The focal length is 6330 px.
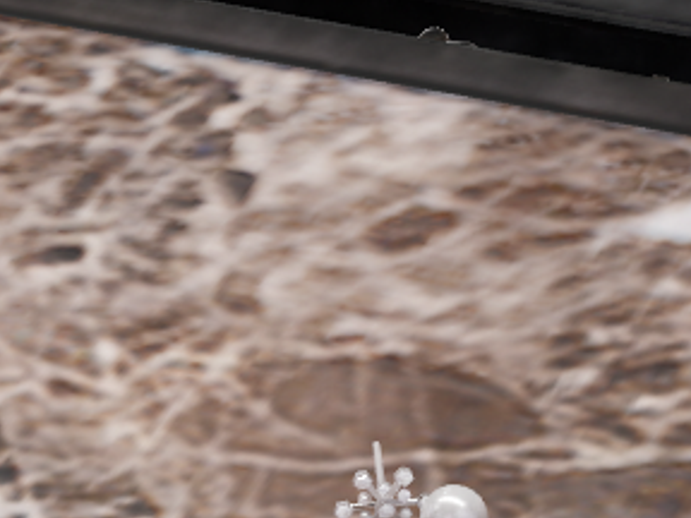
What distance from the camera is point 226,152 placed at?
2.348ft

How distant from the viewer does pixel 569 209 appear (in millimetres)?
700

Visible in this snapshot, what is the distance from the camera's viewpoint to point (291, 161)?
0.71m

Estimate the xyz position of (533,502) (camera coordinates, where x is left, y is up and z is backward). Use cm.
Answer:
(-2.0, -2.5, -66.3)

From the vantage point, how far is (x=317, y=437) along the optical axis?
675 mm

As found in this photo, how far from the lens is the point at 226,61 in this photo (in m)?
0.73

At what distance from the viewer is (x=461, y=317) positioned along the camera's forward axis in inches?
27.08

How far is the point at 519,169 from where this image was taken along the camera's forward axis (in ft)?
2.32

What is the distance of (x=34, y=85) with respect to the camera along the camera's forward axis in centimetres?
73.0

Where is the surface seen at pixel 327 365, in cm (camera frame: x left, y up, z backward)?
(0.2, -1.2, -68.4)

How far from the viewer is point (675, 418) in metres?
0.67
